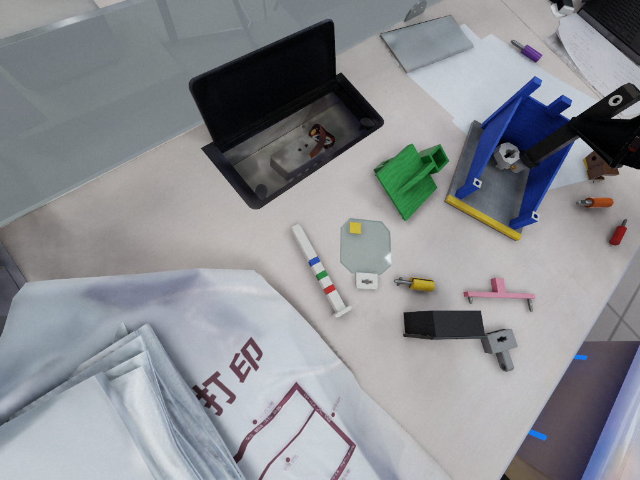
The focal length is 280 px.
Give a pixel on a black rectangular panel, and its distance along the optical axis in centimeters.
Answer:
(272,79), 38.7 centimeters

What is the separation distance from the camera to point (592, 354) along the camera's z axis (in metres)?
0.688

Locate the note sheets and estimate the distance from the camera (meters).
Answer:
(584, 44), 0.636 meters

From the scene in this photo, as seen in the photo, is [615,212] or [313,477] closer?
[313,477]

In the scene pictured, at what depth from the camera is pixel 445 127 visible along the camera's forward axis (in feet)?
1.581

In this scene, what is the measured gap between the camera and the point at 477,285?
409 mm

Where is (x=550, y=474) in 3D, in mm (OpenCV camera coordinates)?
(462, 471, 561)

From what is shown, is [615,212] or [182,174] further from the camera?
[615,212]

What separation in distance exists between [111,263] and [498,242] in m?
0.532

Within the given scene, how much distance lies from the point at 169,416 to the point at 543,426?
79.9 cm

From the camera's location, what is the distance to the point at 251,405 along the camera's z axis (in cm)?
28.0

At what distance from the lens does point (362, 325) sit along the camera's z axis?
1.176ft

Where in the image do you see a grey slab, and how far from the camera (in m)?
(425, 44), 0.522 m

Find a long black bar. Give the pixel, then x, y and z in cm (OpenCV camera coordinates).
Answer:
(569, 137), at (31.2, -12.9, 35.0)

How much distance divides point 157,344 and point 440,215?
400mm

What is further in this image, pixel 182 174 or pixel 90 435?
pixel 182 174

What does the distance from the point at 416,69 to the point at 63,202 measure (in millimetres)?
568

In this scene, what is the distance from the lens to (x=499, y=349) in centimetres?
37.1

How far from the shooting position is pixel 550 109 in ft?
1.316

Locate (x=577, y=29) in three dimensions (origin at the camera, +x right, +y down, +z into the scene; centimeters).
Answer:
(59.7, -48.7, 64.7)

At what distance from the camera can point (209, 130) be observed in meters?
0.365
